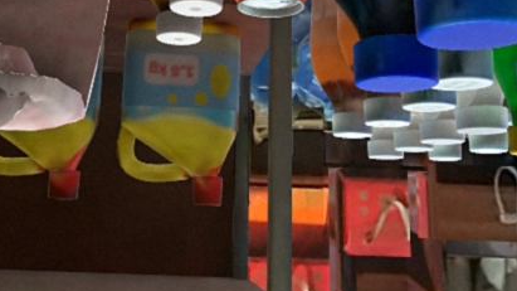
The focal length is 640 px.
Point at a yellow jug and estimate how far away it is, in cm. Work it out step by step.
Pixel: (201, 106)
Endpoints: (122, 98), (238, 104)
Span in pixels = sqrt((238 - 122)**2 + (104 - 98)**2) = 116 px
True span ~ 15.1 cm
Distance = focal length * true span / span in pixels = 640 * 15.1 / 116 = 83.3 cm
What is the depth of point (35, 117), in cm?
18.3
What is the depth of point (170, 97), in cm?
81.5
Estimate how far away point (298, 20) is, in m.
1.449
